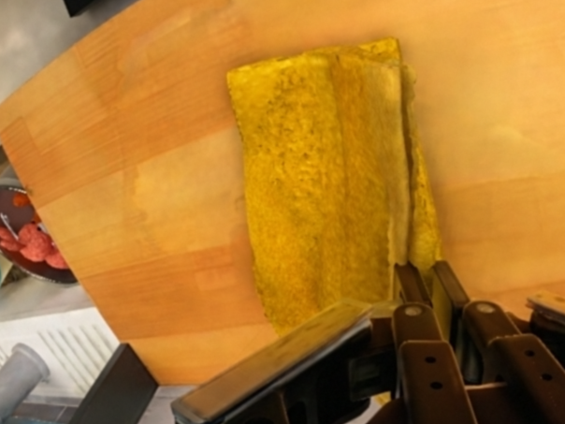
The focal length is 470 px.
Measure the sideways offset of the pink plushie at (x=36, y=250) from the jaws. Reply in plain English.
Answer: Centering the tool tip on the pink plushie at (x=36, y=250) calls for a sideways translation of 289 mm left.
tcp to the pink plushie at (x=36, y=250) along the approach axis, how far
Reply in plain English.
Answer: Counting only the direction the gripper points, the pink plushie at (x=36, y=250) is ahead of the jaw tips by 175 mm.
